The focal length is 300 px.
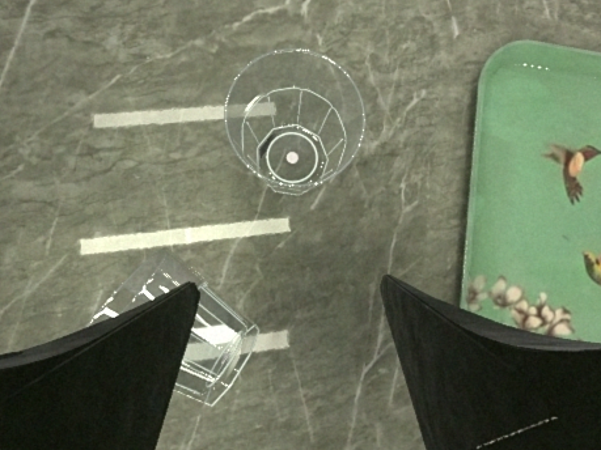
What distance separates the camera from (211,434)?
0.812 ft

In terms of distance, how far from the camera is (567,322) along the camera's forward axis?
0.266 metres

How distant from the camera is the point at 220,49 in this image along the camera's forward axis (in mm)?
270

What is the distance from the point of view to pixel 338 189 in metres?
0.267

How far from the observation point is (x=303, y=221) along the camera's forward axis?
26.3cm

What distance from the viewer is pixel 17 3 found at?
263 mm

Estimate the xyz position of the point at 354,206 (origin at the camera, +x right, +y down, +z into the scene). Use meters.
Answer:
(0.049, -0.016, 0.267)

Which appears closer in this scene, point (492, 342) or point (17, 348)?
point (492, 342)

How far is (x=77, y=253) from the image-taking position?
0.252 metres

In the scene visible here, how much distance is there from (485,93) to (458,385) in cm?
29.0

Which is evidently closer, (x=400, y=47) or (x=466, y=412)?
(x=466, y=412)

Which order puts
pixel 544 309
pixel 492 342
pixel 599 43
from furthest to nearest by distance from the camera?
1. pixel 599 43
2. pixel 544 309
3. pixel 492 342

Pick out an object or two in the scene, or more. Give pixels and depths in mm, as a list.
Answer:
- clear glass (307, 134): 261 mm

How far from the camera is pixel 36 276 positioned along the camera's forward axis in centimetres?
24.9

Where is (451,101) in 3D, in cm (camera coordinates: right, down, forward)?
(14.2, -11.5, 27.8)

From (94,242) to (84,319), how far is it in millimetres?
63

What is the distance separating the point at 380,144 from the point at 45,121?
28.4cm

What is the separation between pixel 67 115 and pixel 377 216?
276 millimetres
